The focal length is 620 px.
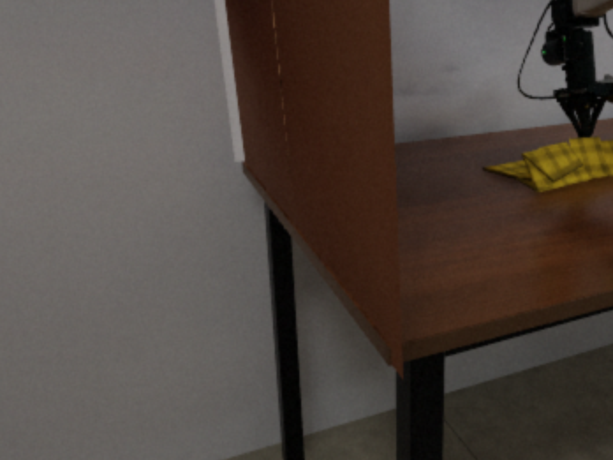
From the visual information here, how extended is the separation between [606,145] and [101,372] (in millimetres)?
1180

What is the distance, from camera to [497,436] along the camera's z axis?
1.60 metres

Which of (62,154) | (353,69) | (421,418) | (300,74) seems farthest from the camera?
(62,154)

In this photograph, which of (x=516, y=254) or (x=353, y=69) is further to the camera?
(x=516, y=254)

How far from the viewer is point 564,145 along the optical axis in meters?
1.14

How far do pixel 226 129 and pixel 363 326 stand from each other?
28.90 inches

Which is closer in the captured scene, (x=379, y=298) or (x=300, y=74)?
(x=379, y=298)

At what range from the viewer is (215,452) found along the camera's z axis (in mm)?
1612

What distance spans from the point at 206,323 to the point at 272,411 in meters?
0.31

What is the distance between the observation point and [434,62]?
4.660ft

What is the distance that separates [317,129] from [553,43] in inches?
27.04

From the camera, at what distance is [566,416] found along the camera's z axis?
5.379ft

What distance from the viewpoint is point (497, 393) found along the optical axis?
175.5 centimetres

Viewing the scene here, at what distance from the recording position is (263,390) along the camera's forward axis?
5.223ft

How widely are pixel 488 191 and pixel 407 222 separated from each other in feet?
0.72

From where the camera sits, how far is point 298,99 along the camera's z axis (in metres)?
0.84

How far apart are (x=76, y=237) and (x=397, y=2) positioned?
844 mm

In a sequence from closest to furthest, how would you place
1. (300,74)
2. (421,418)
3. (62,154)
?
(421,418), (300,74), (62,154)

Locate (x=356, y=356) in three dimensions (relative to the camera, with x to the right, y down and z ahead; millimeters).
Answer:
(136, 327, 1643)

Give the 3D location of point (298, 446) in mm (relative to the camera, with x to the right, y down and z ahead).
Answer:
(-12, 517, 1556)

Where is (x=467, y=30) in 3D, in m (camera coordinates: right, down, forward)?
(0.387, -0.479, 1.416)

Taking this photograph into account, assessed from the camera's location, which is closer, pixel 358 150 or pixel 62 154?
pixel 358 150

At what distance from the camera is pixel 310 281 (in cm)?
152.6
